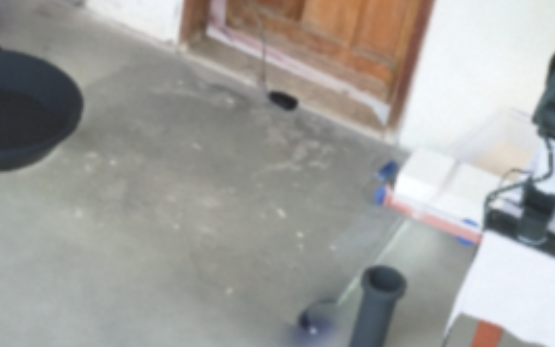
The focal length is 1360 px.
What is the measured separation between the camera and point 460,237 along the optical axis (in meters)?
4.112

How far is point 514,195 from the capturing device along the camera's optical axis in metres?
3.048

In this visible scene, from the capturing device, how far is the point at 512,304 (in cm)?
298.8

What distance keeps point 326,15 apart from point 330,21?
0.025 m

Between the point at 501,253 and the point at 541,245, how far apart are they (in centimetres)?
8.9

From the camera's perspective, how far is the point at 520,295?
2.965 metres

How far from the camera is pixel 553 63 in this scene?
3357 millimetres

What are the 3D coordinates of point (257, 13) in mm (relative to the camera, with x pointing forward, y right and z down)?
(4684, -67, -549)

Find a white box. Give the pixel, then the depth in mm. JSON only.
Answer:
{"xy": [439, 178], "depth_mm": 4113}

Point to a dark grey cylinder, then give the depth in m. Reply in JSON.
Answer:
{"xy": [389, 289], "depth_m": 3.627}

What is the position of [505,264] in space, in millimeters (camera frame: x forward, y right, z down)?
(2942, 497, 197)

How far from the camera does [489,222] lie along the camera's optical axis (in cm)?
293.6

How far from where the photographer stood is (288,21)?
4.606 meters

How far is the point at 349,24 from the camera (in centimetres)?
444.4
